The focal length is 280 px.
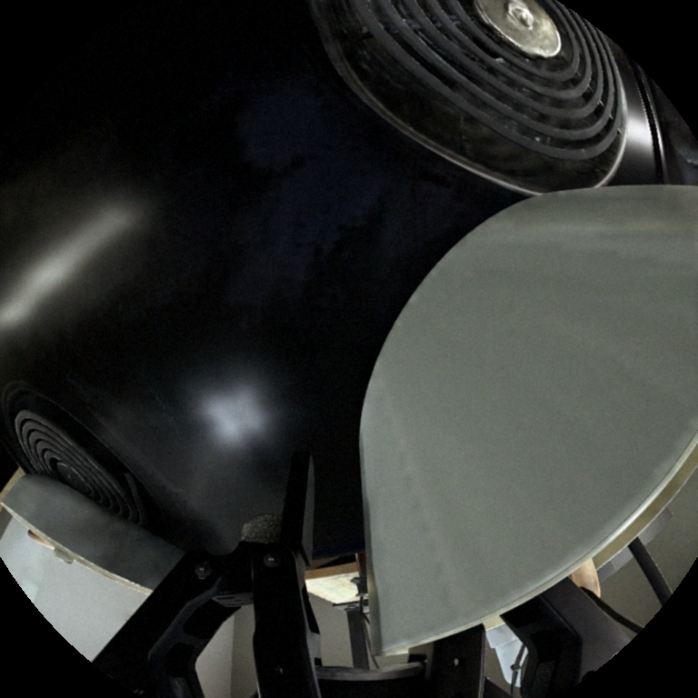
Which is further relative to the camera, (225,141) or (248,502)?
(248,502)

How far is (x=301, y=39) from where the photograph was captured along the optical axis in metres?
0.064

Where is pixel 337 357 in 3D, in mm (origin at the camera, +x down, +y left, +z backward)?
(4, 5, -131)

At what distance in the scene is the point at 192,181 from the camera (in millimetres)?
88

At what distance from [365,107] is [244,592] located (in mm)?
168

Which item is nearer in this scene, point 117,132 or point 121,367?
point 117,132

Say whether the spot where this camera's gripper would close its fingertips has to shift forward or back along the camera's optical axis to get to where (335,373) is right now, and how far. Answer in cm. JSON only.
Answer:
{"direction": "forward", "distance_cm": 3.4}

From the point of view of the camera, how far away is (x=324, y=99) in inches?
3.16

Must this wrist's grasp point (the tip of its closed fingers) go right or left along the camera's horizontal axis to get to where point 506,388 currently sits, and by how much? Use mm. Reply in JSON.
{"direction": "right", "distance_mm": 19}

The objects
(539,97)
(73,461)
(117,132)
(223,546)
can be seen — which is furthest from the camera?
(223,546)

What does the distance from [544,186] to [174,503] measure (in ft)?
1.104

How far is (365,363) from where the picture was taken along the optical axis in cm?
13.5

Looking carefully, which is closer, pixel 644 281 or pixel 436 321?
pixel 644 281

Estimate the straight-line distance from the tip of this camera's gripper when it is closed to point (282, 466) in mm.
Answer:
81

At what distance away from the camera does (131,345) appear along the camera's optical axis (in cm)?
11.6

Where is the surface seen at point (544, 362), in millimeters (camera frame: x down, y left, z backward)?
(2, -28, -33)

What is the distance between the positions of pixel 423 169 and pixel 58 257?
191 mm

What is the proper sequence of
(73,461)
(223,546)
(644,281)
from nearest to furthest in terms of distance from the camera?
1. (644,281)
2. (73,461)
3. (223,546)

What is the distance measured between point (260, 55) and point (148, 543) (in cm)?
33.2

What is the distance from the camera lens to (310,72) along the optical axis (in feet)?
0.240

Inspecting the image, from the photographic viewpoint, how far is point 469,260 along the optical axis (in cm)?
7.2

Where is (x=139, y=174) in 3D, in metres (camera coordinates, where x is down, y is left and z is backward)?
(-0.077, 0.092, -0.081)

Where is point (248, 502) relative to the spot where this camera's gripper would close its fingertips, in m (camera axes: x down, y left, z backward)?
(0.068, 0.079, -0.076)

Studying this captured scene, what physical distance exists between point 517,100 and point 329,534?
322 millimetres

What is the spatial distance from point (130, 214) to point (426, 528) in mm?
152

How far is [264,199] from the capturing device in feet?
0.318

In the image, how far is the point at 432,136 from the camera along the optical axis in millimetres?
102
